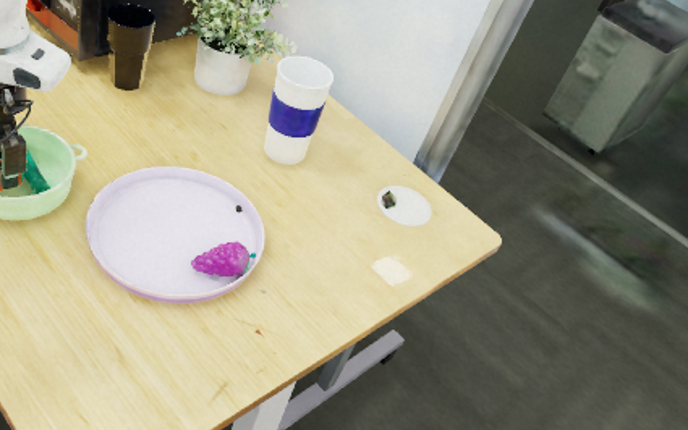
Comparing the lavender round plate located at (157, 225) and point (379, 128), the more distant object is point (379, 128).
The scene depth at the green plant located at (217, 55) is 46.6 inches.
The Euclidean distance from the purple toy grapes located at (209, 264) to point (258, 57) measures 15.6 inches.
The distance from the camera to the white cup located at (305, 81) is 44.3 inches.
The distance between the lens and the dark cup located at (131, 65) is 45.0 inches.
Going straight from the green plant located at (217, 55) to the dark cup located at (131, 65) covers 5.7 inches.
